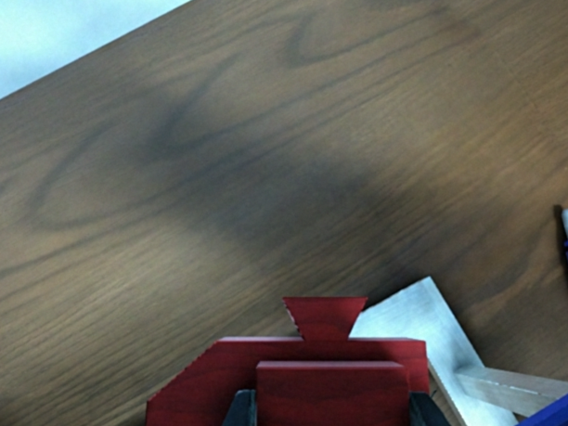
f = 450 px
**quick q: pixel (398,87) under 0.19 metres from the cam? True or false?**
False.

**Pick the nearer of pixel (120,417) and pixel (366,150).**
Pixel (120,417).

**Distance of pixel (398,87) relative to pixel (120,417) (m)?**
0.322 metres.

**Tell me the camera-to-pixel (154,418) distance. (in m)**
0.104 metres.

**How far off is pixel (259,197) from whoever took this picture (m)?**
0.347 metres.

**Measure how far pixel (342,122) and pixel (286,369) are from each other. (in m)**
0.291 metres.

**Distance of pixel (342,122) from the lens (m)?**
0.363 metres.

